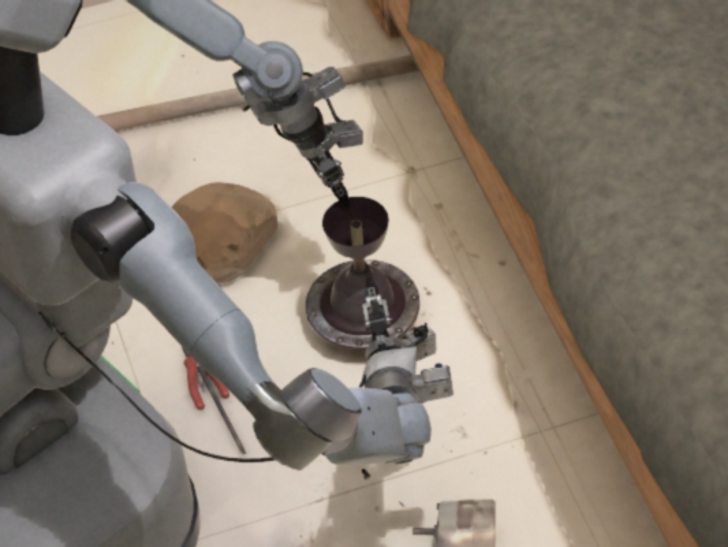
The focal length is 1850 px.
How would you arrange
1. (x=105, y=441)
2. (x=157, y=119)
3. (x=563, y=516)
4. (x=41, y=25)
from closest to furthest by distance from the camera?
(x=41, y=25), (x=105, y=441), (x=563, y=516), (x=157, y=119)

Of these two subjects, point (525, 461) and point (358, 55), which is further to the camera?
point (358, 55)

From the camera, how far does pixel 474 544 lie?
2842 millimetres

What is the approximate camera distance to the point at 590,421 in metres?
3.071

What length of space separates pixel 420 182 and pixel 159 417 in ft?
2.753

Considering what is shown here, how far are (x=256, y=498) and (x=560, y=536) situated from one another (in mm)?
495

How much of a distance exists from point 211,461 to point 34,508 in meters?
0.424

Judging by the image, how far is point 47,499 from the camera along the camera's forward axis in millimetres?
2711

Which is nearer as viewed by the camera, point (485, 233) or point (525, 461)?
point (525, 461)

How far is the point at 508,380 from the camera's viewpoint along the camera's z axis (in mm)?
3134

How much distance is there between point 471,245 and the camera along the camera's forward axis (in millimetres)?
3334

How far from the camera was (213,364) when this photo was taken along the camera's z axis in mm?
2332

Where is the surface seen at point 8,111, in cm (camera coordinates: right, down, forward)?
(-46.7, -21.3, 242.7)

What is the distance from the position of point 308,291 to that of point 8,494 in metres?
0.763

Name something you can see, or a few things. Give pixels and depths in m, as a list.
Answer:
- dark purple-grey funnel (373, 216): 3.084 m
- red handled pliers (193, 365): 3.172 m

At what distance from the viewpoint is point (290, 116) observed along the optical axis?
2902 mm

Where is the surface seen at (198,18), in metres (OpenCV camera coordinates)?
(-0.252, -0.389, 2.821)

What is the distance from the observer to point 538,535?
2934 millimetres
